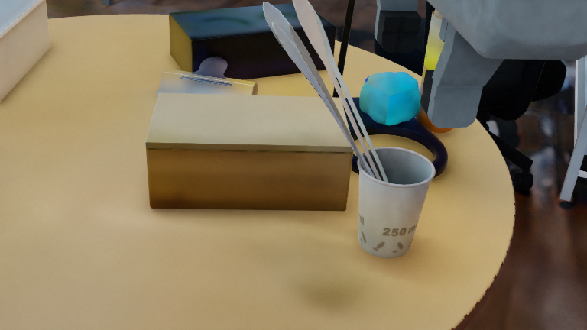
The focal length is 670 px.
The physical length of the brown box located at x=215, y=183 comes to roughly 22.6 centimetres.
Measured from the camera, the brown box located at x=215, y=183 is 75.2 centimetres away.
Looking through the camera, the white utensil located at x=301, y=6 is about 67.6 centimetres away.
